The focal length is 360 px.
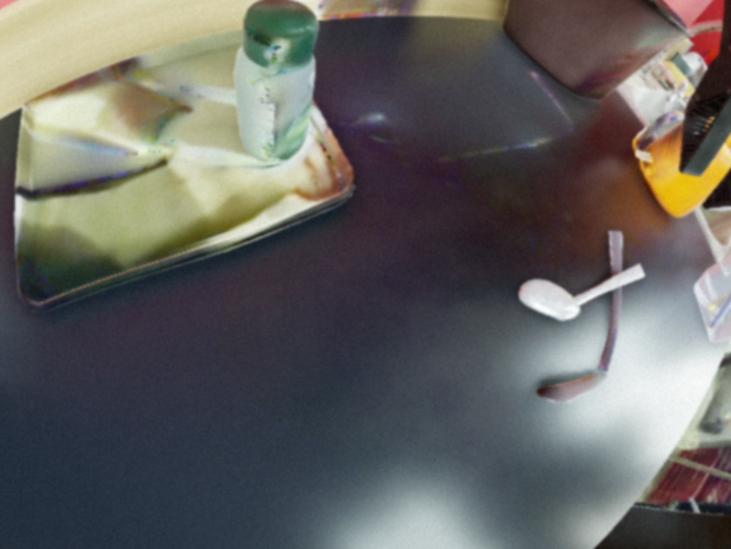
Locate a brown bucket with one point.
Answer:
(592, 11)

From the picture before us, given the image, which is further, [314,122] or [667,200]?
[667,200]

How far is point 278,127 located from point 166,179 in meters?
0.07

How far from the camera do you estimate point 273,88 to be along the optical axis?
0.14 meters

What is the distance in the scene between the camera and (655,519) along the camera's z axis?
1.355 feet

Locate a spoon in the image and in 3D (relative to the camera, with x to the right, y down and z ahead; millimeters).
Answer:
(533,290), at (101, 10, 203)

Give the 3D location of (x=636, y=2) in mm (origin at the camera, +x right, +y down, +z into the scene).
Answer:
(229, -219, 180)

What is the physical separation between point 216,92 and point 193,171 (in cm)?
6.4

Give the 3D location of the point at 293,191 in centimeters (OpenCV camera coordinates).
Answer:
(-3.8, -4.4, 18.7)

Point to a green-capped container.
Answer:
(271, 131)

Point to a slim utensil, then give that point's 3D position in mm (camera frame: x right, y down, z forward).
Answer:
[566, 392], at (112, 65, 174)

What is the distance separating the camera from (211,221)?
0.17 m

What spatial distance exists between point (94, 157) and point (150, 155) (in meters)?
0.04

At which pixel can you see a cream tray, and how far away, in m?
[129,176], 0.167 m

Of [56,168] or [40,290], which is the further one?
[56,168]

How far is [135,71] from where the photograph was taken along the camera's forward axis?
190 millimetres

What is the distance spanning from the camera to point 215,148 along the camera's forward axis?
18.5 cm

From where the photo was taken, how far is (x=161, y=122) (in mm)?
182

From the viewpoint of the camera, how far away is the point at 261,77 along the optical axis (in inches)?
5.19

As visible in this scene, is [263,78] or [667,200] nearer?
[263,78]

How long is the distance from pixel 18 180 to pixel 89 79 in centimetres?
8.9

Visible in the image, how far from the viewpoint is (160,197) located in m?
0.17
